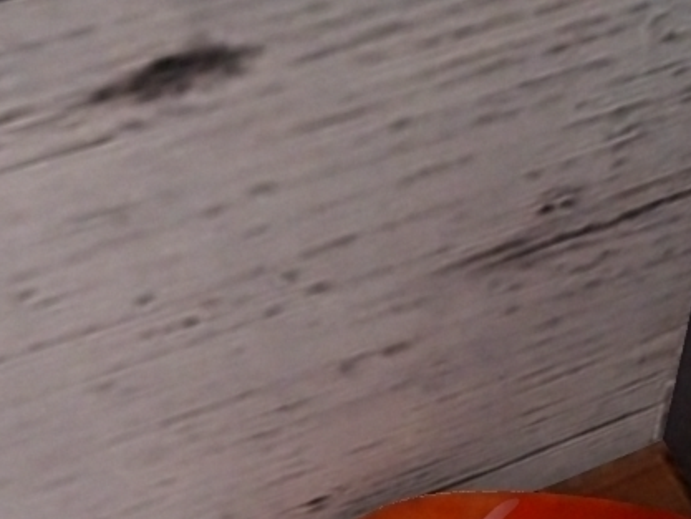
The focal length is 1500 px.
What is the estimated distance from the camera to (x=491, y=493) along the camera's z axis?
7.49 inches

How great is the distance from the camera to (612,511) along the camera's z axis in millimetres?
185

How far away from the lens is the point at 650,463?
0.219m

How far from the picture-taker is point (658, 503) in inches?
8.46
